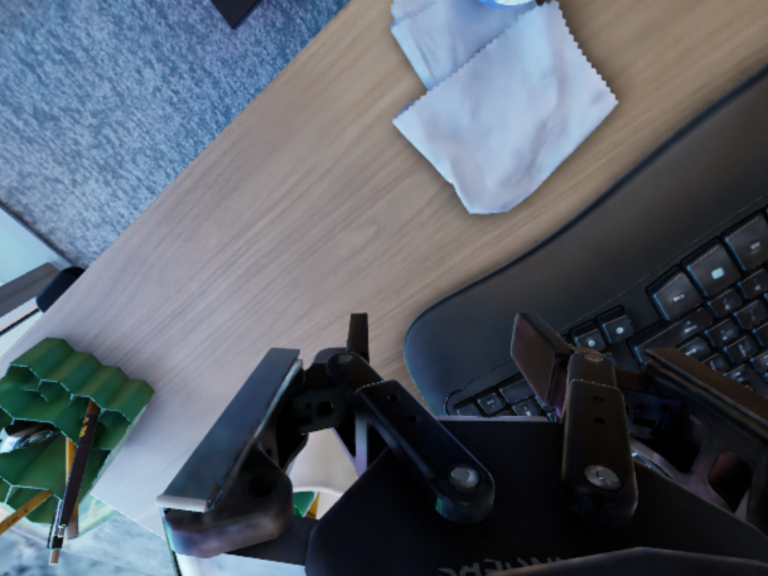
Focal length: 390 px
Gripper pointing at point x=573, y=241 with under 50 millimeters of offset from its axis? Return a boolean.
False
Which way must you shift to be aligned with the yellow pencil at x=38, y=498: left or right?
Left.
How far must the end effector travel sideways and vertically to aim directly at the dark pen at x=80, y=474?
255 millimeters to the left, 163 millimeters down.
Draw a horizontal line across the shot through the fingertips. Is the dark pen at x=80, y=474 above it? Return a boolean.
False.
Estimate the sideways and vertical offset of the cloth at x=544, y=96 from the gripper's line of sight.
73 millimeters to the right, 99 millimeters up.
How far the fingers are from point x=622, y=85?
Approximately 202 millimeters.
